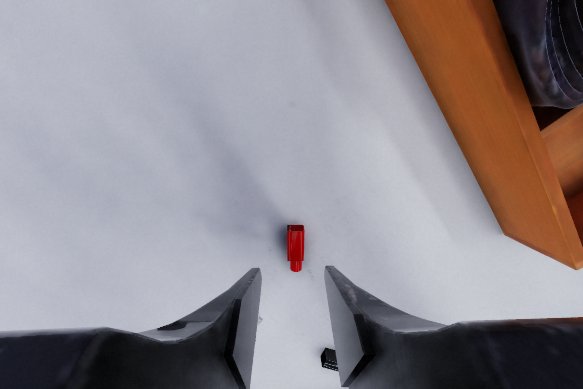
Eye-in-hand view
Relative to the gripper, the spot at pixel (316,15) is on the right.
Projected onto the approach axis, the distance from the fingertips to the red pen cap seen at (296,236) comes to 2.7 centimetres.
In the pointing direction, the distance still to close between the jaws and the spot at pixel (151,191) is 5.0 centimetres.
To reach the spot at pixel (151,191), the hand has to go left.
